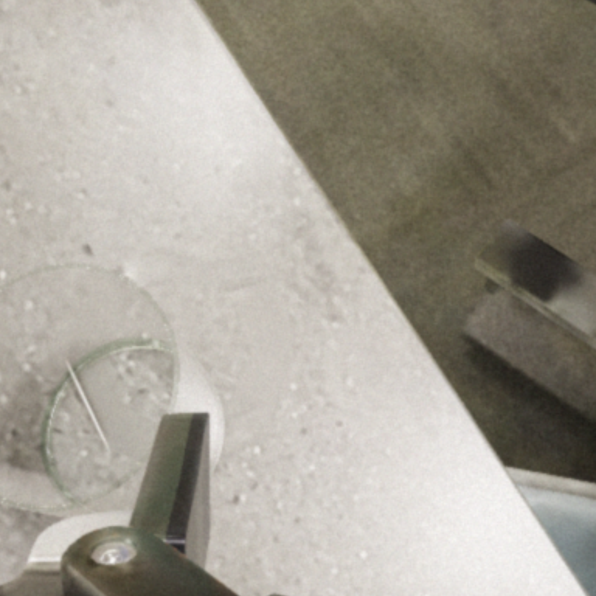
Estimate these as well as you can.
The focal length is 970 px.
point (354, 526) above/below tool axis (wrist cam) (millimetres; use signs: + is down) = 125
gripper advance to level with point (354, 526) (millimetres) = 180
